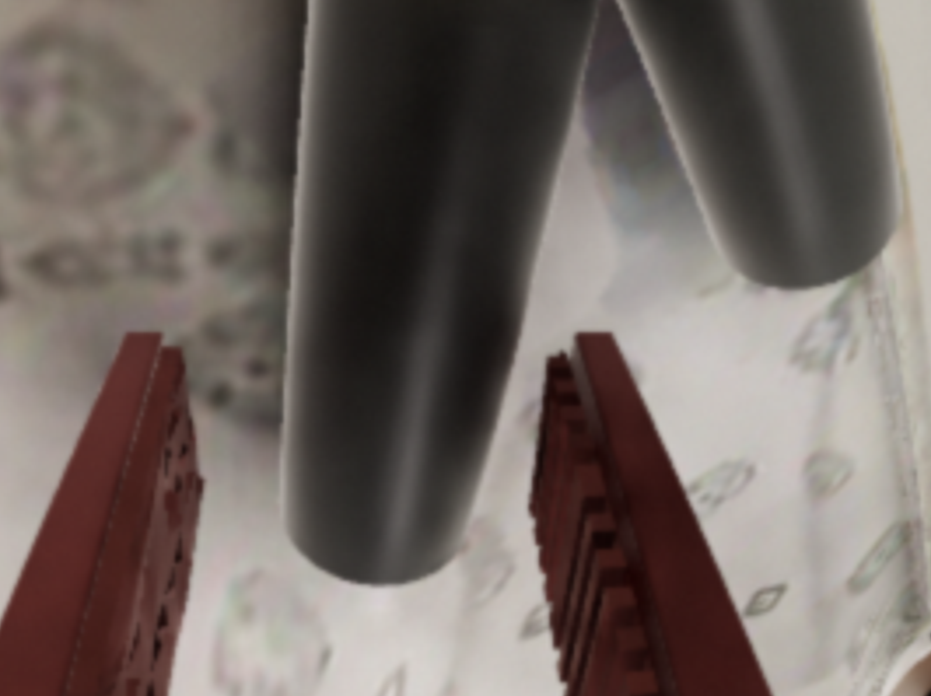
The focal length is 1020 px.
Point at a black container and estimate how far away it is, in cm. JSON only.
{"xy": [498, 54], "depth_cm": 7.2}
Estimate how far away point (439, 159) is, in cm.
7.7
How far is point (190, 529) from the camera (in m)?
0.098
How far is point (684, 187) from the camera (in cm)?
11.9
